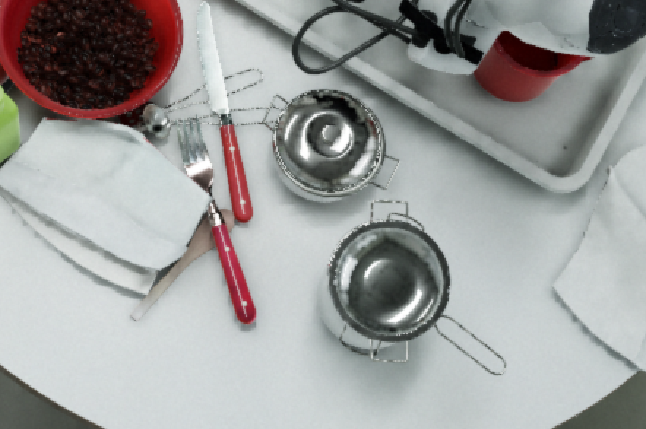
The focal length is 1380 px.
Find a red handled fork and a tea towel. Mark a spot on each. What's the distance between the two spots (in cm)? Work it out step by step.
Red handled fork: at (246, 310), depth ≈ 117.5 cm
Tea towel: at (132, 234), depth ≈ 117.5 cm
Offset in the image plane ≈ 11.6 cm
Depth offset = 117.5 - 117.5 = 0.0 cm
Straight-line distance = sqrt(offset in the image plane^2 + depth offset^2) = sqrt(11.6^2 + 0.0^2) = 11.6 cm
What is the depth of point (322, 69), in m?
1.10
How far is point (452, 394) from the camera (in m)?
1.18
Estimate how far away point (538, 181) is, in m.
1.22
